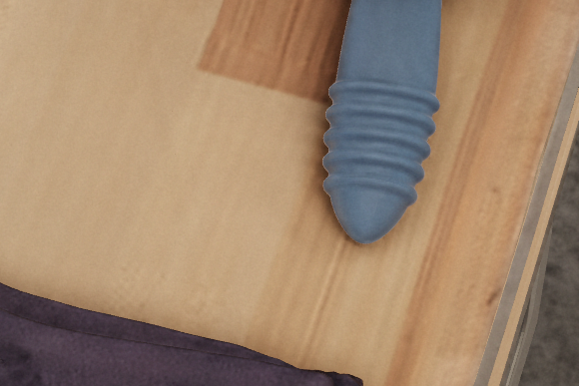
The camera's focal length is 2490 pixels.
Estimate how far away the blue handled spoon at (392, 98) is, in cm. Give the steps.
Real size: about 2.4 cm
Edges: (328, 90), (440, 105)
Apparent size = sqrt((440 - 328)^2 + (105 - 90)^2) = 113 px
Depth = focal length * real size / apparent size = 2490 * 2.4 / 113 = 52.9 cm
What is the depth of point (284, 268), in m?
0.535
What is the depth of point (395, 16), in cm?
54.1
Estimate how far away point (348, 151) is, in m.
0.531
